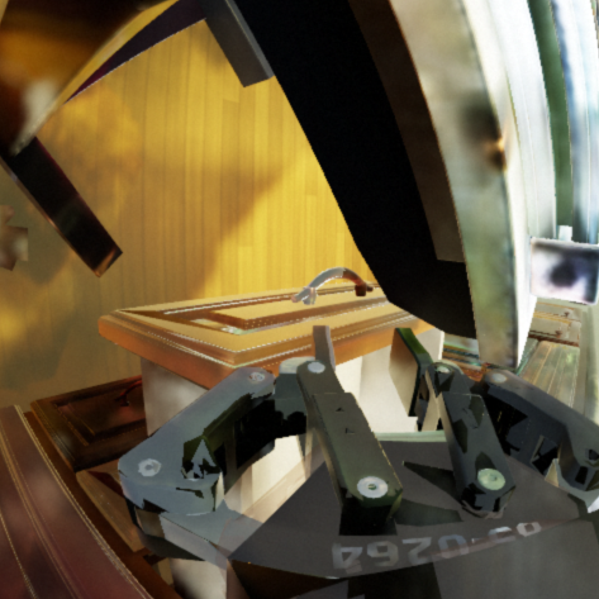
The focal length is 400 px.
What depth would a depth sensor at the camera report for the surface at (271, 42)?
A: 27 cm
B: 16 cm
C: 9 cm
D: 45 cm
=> B: 16 cm
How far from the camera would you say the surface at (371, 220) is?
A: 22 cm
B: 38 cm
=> A: 22 cm
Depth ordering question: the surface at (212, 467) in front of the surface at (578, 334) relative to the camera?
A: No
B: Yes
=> B: Yes
